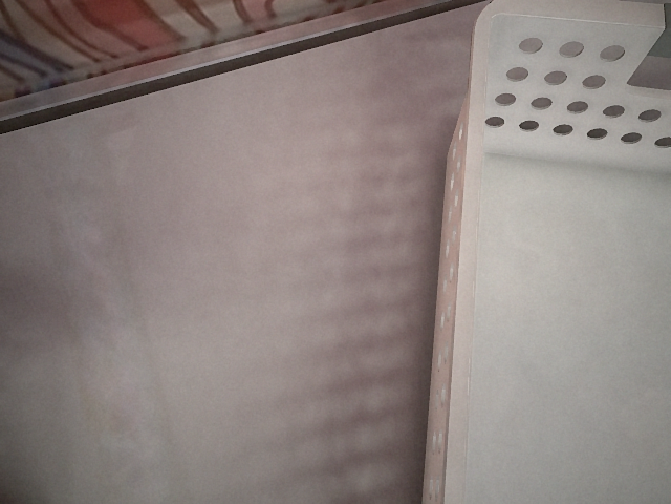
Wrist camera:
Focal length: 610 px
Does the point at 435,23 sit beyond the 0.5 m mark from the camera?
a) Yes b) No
b)
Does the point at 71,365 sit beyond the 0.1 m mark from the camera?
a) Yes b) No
a)
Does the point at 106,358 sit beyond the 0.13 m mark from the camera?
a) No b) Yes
b)
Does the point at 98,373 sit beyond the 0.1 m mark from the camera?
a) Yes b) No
a)
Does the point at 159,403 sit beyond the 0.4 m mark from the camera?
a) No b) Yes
a)
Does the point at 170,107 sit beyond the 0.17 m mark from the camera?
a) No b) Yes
b)
